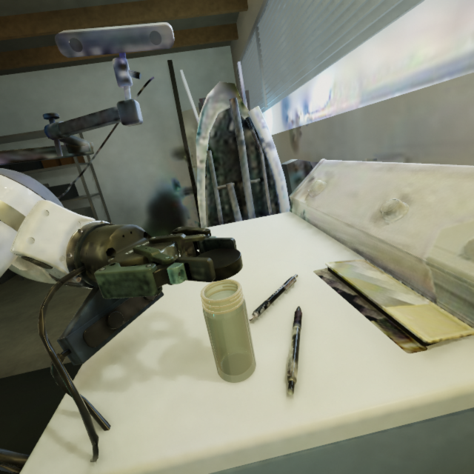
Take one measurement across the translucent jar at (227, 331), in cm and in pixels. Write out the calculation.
Real size ≈ 4.5 cm
Edges: (209, 335), (250, 327)
Apparent size = √((250 - 209)² + (335 - 327)²) = 42 px
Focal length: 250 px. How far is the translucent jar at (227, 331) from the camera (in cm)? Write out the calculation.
Depth = focal length × real size / apparent size = 250 × 4.5 / 42 = 26.8 cm
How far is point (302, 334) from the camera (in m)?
0.33
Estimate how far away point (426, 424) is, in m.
0.24
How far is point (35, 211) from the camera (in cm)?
26.4
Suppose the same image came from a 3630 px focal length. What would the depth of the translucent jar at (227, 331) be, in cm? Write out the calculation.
Depth = focal length × real size / apparent size = 3630 × 4.5 / 42 = 388.9 cm
